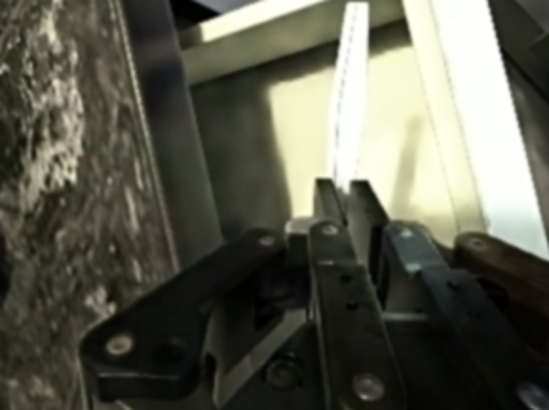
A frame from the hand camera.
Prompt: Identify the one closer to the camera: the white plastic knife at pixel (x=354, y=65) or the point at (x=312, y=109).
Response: white plastic knife at pixel (x=354, y=65)

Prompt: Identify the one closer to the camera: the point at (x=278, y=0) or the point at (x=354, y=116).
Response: point at (x=354, y=116)

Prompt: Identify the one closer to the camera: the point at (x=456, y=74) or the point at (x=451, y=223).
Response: point at (x=456, y=74)

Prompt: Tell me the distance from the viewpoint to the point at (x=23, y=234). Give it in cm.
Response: 21.1

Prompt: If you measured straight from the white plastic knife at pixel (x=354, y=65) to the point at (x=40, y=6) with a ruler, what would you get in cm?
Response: 14.7

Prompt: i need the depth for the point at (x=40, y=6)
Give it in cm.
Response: 18.3

